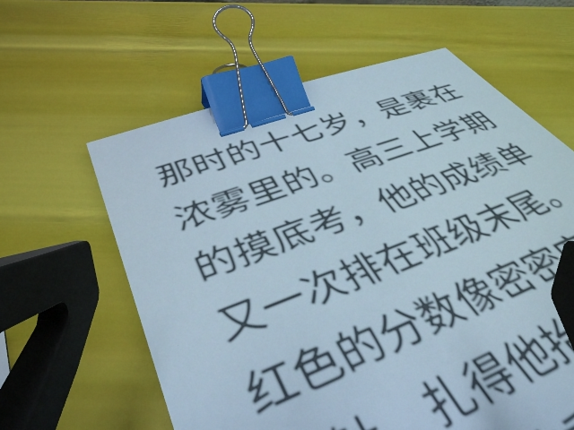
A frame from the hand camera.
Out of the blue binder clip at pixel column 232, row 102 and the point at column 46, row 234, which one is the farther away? blue binder clip at pixel column 232, row 102
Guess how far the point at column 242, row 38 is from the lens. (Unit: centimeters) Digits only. 30.5
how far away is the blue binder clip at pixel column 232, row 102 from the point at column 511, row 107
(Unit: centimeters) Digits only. 14.2
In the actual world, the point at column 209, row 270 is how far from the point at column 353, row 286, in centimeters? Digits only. 5.4
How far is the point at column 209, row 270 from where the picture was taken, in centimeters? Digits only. 18.7
